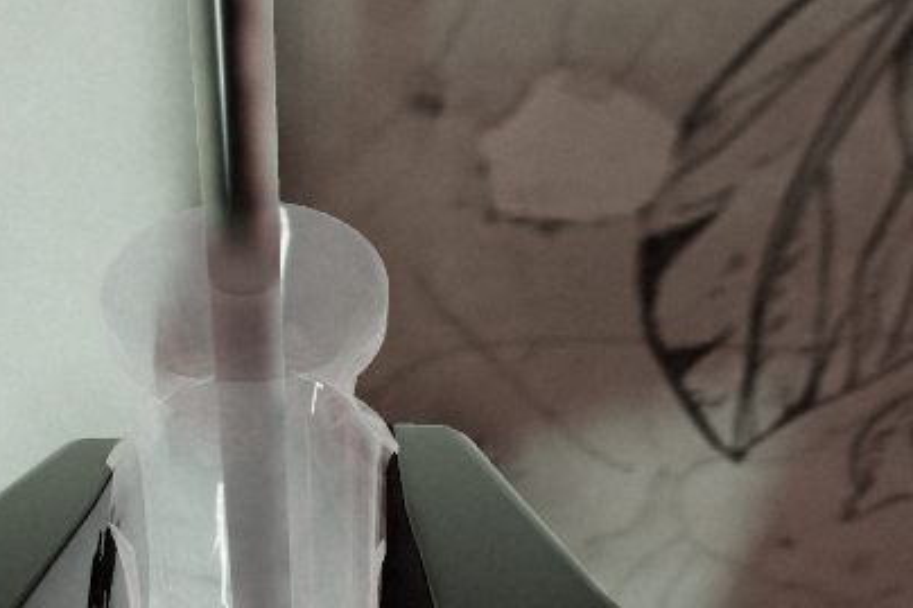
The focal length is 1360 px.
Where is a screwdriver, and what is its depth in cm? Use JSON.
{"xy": [233, 525], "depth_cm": 7.5}
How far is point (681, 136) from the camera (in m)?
0.09
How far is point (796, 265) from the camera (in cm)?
9.2
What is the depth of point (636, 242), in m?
0.09
